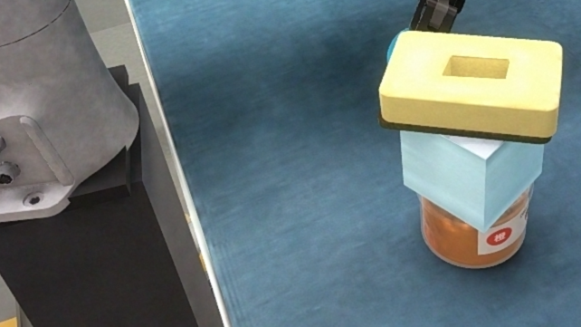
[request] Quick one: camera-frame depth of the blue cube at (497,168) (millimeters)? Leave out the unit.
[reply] 463
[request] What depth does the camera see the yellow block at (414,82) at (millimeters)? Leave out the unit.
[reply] 461
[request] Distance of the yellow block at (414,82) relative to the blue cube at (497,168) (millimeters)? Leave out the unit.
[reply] 74
